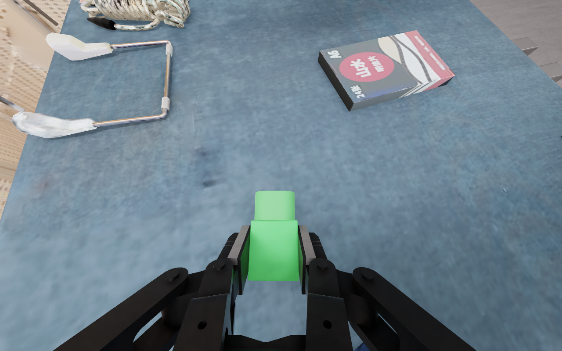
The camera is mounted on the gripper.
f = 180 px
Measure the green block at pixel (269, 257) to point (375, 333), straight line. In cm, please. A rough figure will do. A string stretched from the green block at pixel (269, 257) to point (375, 333) would measure 6 cm.
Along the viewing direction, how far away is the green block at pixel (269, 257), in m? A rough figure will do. Measured from the camera, the green block at pixel (269, 257) is 0.11 m away.
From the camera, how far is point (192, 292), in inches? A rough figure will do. The range from the camera to point (192, 292) is 3 in.
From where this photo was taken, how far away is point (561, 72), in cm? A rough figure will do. Seen from the camera, point (561, 72) lies at a depth of 30 cm.
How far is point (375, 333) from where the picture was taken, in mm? Measured from the camera, point (375, 333) is 72 mm away.
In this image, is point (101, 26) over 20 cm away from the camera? yep
